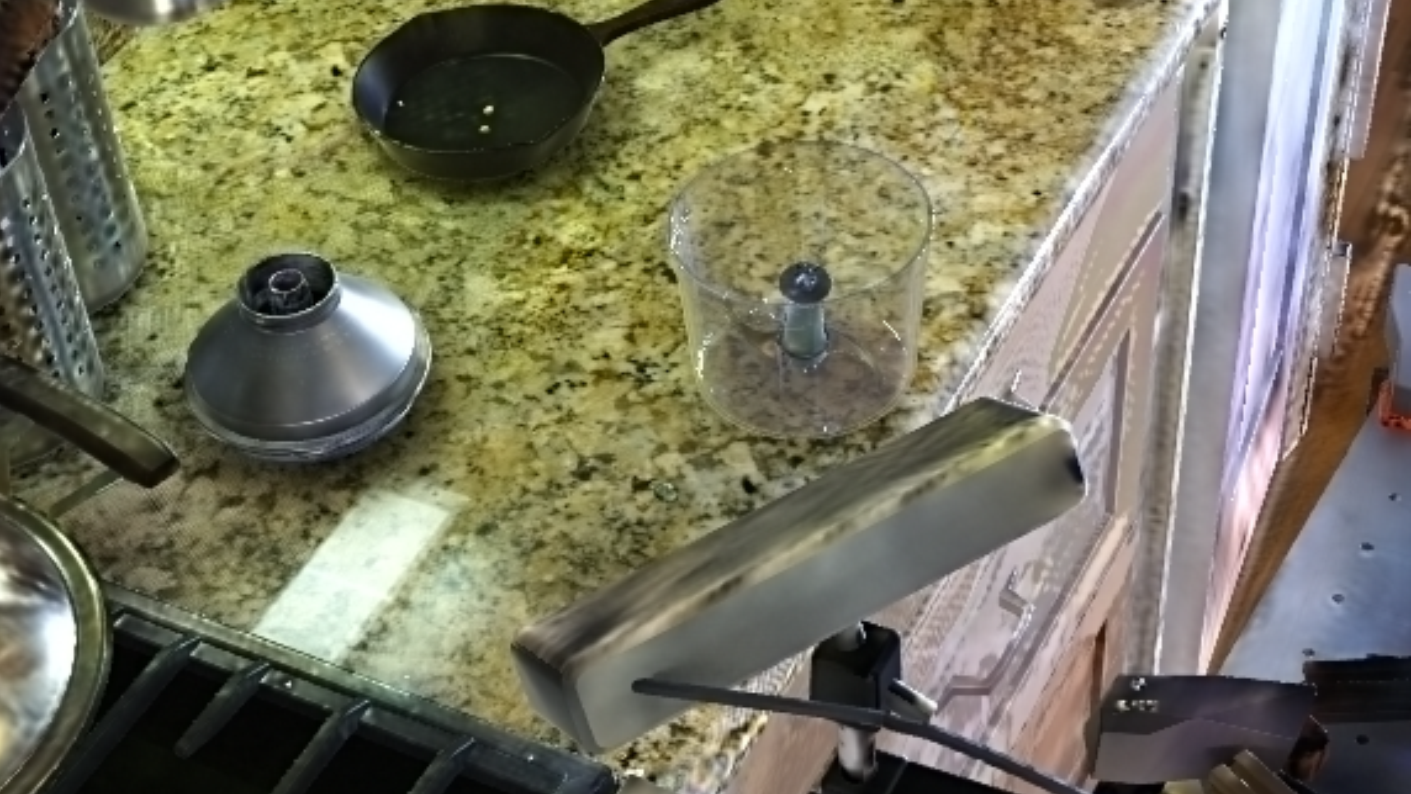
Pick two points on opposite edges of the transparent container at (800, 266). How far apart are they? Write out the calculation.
True size ≈ 16.1 cm
Edges: (800, 141), (800, 438)
Size in the image = 438 − 141 = 297 px
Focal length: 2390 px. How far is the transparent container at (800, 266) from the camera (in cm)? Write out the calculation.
Distance = focal length × true size ÷ size in the image = 2390 × 16.1 ÷ 297 = 129.6 cm
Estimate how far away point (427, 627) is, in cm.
120.1
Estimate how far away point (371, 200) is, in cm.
145.8
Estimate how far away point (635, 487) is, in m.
1.252
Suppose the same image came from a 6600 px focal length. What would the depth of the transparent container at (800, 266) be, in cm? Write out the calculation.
Distance = focal length × true size ÷ size in the image = 6600 × 16.1 ÷ 297 = 357.8 cm
